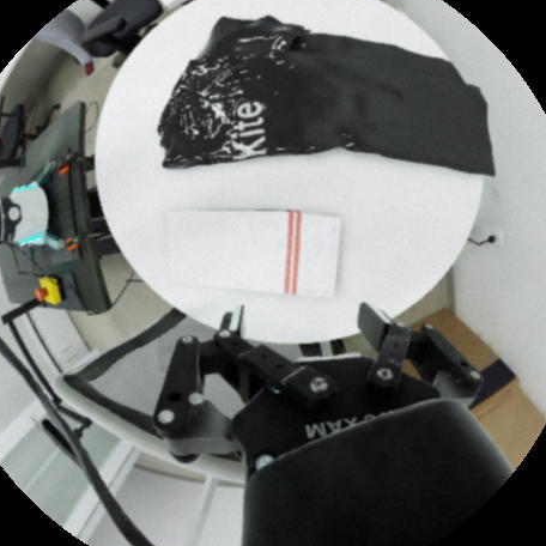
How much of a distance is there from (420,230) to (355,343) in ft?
3.549

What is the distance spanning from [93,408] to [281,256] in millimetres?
350

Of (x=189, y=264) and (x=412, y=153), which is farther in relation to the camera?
(x=189, y=264)

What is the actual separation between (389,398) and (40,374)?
0.961 meters

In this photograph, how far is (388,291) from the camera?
16.04 inches

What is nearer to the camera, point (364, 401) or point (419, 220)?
point (364, 401)

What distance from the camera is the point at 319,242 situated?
37.4 cm

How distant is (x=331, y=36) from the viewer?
0.249 metres

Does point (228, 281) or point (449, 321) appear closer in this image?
point (228, 281)

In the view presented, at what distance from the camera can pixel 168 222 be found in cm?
40.1

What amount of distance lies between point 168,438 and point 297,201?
376 millimetres

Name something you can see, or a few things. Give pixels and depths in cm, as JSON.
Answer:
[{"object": "desk chair", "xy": [128, 52], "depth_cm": 47.5}, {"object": "stop button", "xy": [59, 293], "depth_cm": 44.6}]

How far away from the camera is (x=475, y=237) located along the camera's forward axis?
0.707 metres

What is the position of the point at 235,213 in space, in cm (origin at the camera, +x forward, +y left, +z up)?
(37.8, 6.5, 10.4)

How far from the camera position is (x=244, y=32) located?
250 mm

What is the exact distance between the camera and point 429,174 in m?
0.328

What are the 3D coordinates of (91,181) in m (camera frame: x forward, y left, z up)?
(1.128, 1.284, 0.654)

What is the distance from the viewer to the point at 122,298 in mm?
1382
